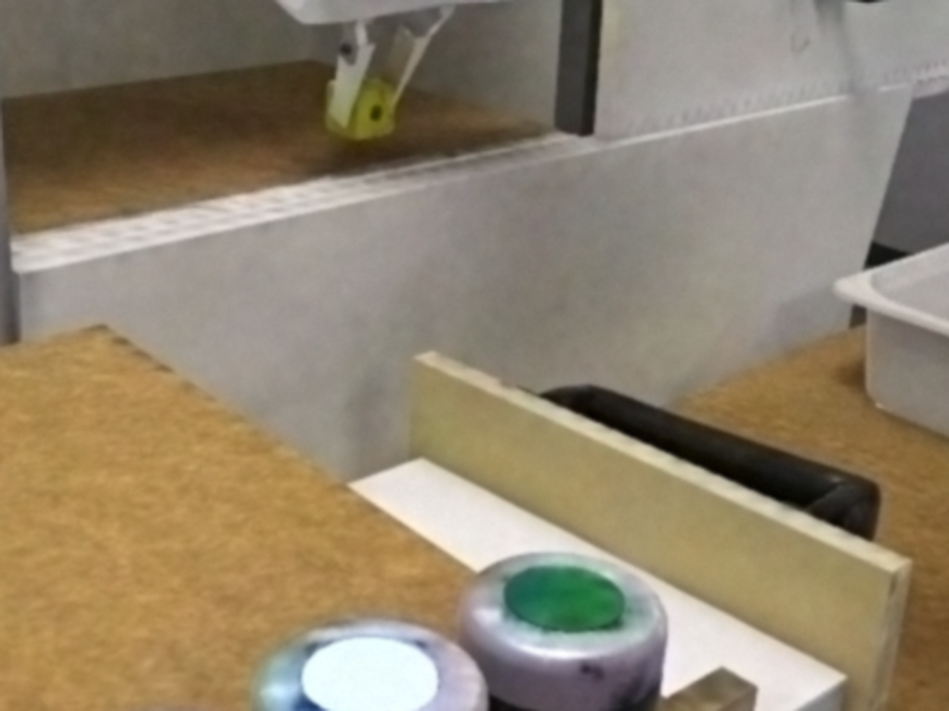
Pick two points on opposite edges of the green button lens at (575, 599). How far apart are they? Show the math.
True size ≈ 3.9 cm
Edge pixels: (505, 599), (623, 599)
Apparent size = 623 - 505 = 118 px
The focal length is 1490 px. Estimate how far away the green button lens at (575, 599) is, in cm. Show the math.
Distance from the camera = focal length × true size / apparent size = 1490 × 3.9 / 118 = 49.2 cm
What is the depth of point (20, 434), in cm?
66.3
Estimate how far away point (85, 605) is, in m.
0.542
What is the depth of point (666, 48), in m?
1.107
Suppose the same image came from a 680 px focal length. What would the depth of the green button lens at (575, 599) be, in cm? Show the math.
Distance from the camera = focal length × true size / apparent size = 680 × 3.9 / 118 = 22.5 cm
